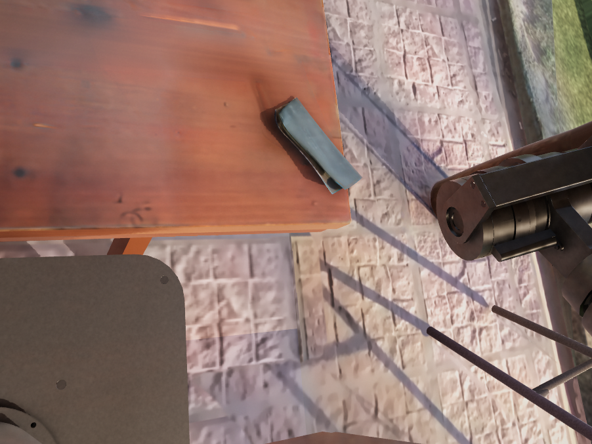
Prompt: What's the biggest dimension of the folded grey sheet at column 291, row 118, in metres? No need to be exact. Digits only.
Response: 0.13

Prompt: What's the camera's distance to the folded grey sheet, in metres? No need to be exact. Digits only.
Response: 0.71

